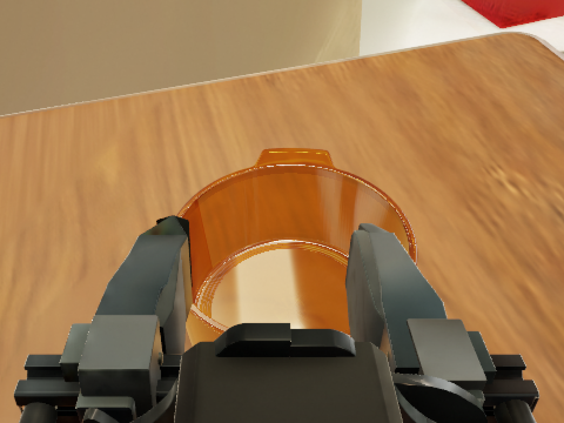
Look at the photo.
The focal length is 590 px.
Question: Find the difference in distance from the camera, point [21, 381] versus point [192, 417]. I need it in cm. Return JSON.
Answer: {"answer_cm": 3.9}

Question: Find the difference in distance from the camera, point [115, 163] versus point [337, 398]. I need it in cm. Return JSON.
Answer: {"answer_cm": 22.2}

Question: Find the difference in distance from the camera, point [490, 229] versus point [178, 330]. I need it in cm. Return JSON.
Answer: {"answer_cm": 13.2}

